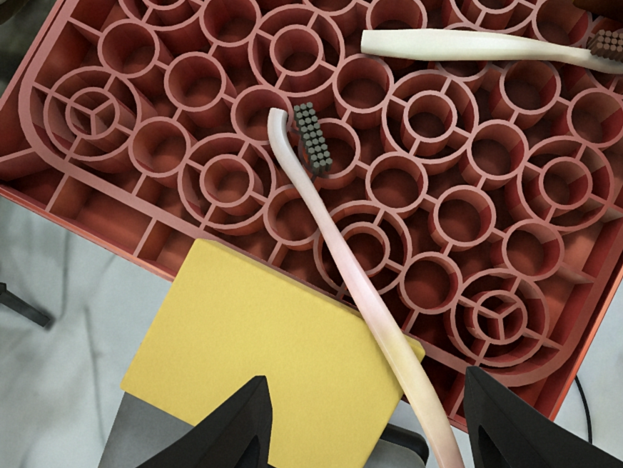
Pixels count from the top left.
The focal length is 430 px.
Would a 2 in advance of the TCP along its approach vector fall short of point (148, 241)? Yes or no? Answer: yes
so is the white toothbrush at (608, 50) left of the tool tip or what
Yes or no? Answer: no
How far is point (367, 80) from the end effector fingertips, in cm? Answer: 17 cm
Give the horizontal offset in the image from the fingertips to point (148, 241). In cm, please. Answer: left 10 cm
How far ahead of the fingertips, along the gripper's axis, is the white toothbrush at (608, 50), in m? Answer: 0.13 m
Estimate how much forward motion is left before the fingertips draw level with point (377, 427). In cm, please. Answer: 4 cm
